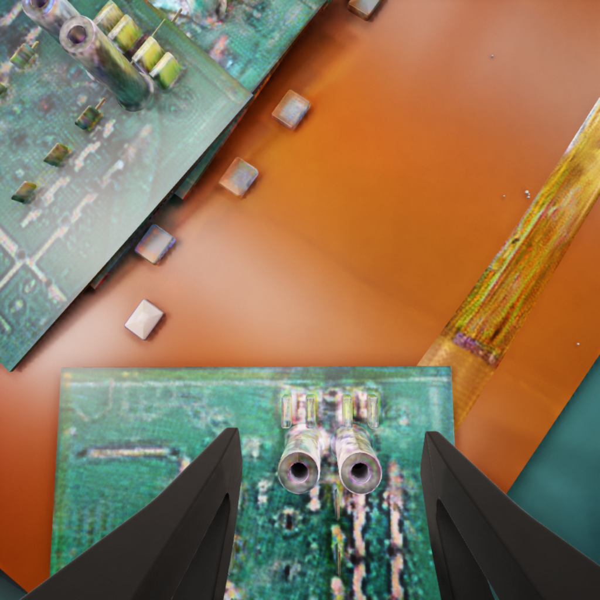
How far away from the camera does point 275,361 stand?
0.472 ft

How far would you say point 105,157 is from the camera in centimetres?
14.2

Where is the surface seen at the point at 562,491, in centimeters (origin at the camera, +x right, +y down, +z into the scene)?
(8.8, 6.4, 14.3)

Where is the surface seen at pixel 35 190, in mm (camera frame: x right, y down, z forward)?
(-89, -37, 145)

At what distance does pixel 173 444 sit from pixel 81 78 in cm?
12.5

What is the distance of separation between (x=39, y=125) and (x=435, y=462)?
6.29 inches

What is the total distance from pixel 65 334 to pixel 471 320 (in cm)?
13.8

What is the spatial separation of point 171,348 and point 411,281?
84 millimetres

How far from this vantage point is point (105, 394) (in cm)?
14.1

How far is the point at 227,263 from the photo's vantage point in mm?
148

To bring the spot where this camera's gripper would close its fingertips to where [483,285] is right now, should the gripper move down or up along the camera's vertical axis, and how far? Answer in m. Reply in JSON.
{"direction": "up", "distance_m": 0.042}

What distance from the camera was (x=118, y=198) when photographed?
0.141 meters

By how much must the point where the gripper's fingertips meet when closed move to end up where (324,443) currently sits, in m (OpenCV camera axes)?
(0.000, 0.008, 0.029)

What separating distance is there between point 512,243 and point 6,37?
0.611ft

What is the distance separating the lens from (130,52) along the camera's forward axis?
0.142m

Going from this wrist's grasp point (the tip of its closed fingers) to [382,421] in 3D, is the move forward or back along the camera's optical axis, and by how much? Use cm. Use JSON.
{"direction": "forward", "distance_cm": 2.9}

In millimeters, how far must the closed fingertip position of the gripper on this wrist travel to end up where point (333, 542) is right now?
46

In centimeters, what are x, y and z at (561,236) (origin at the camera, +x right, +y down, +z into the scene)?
(8.7, -2.1, 14.2)

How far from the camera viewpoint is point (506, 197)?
0.146m

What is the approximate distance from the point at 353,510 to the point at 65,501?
0.301ft

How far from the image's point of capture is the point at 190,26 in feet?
0.472

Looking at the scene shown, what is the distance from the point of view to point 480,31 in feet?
0.501
